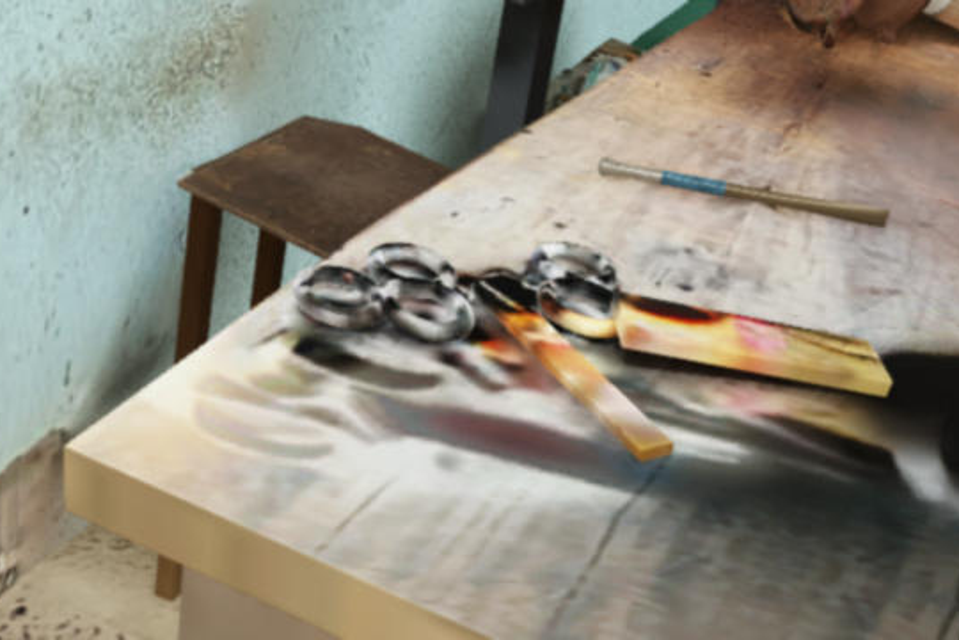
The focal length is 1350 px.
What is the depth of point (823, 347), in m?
0.692
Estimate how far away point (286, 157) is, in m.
1.594
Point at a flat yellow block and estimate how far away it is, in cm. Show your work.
Pixel: (745, 340)
Endpoints: (612, 317), (887, 371)
Size in pixels = √((887 − 612)² + (371 − 317)²) = 280 px
Real size ≈ 14.5 cm
Depth = focal length × real size / size in pixels = 1350 × 14.5 / 280 = 69.9 cm
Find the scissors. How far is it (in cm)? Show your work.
Pixel: (404, 322)
Endpoints: (298, 273), (465, 298)
Size in pixels = √((465 − 298)² + (298 − 273)²) = 169 px
Real size ≈ 8.3 cm
Depth = focal length × real size / size in pixels = 1350 × 8.3 / 169 = 66.3 cm
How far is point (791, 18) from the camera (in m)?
1.281
